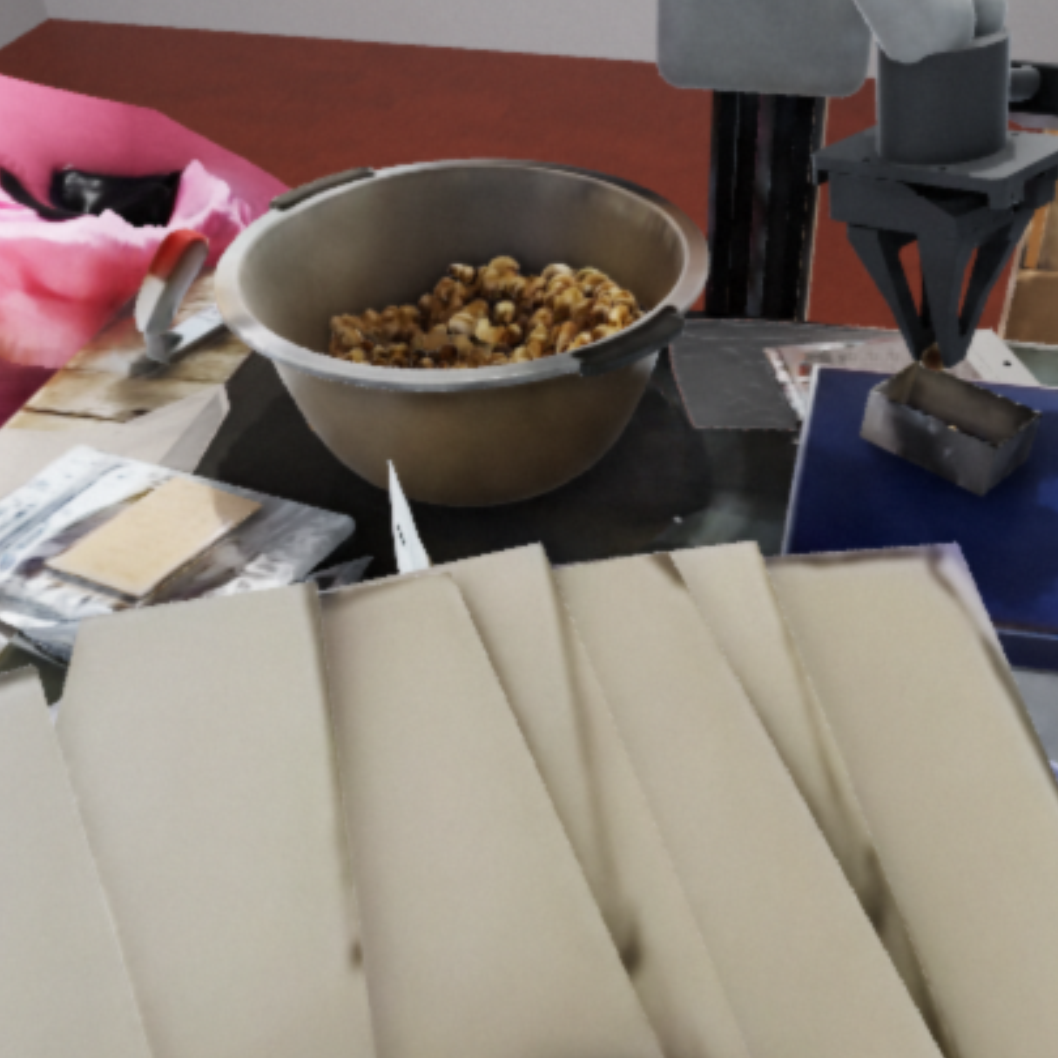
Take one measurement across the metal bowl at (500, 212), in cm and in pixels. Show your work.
Real span: about 25.8 cm
Opposite edges: (232, 333), (684, 333)
Span in the image = 684 - 232 = 452 px
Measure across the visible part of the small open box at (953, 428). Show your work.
Real span: about 8.5 cm
Opposite edges: (870, 393), (1023, 459)
Span in the image = sqrt((1023 - 870)^2 + (459 - 393)^2) = 167 px
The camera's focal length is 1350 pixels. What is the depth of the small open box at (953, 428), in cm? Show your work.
Distance = focal length * real span / span in the image = 1350 * 8.5 / 167 = 68.7 cm
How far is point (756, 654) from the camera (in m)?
0.400
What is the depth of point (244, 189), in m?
1.194
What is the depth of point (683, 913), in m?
0.346
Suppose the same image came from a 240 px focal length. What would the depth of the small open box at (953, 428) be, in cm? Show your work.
Distance = focal length * real span / span in the image = 240 * 8.5 / 167 = 12.2 cm
